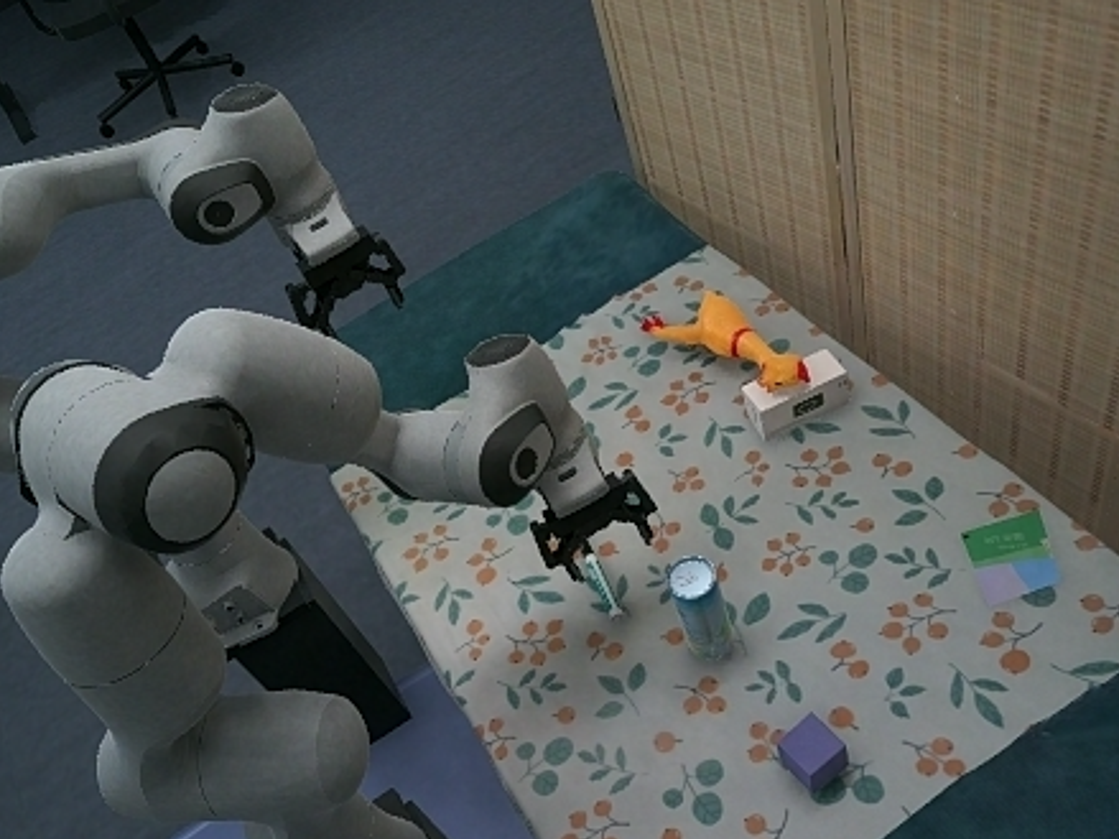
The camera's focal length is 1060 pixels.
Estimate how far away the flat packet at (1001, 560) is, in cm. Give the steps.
True span ≈ 9.1 cm
Opposite edges: (974, 570), (1049, 545)
Span in pixels = √((1049 − 974)² + (570 − 545)²) = 79 px
Distance = focal length × true span / span in pixels = 1060 × 9.1 / 79 = 122.1 cm
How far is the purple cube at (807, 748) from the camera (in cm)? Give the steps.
True span ≈ 6.8 cm
Opposite edges: (790, 730), (835, 776)
Span in pixels = √((835 − 790)² + (776 − 730)²) = 64 px
Distance = focal length × true span / span in pixels = 1060 × 6.8 / 64 = 112.6 cm
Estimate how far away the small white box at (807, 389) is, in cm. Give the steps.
True span ≈ 13.8 cm
Opposite edges: (749, 416), (845, 372)
Span in pixels = √((845 − 749)² + (416 − 372)²) = 106 px
Distance = focal length × true span / span in pixels = 1060 × 13.8 / 106 = 138.0 cm
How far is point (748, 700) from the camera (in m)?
1.227
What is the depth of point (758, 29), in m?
1.450
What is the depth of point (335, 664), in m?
1.620
